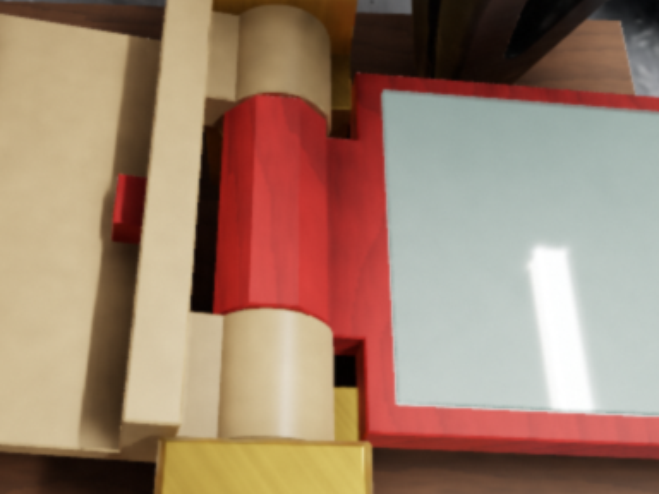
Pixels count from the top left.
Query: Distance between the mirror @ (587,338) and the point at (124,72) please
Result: around 7.9 cm
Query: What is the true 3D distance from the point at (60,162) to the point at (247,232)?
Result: around 3.1 cm
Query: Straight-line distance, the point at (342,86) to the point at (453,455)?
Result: around 6.1 cm
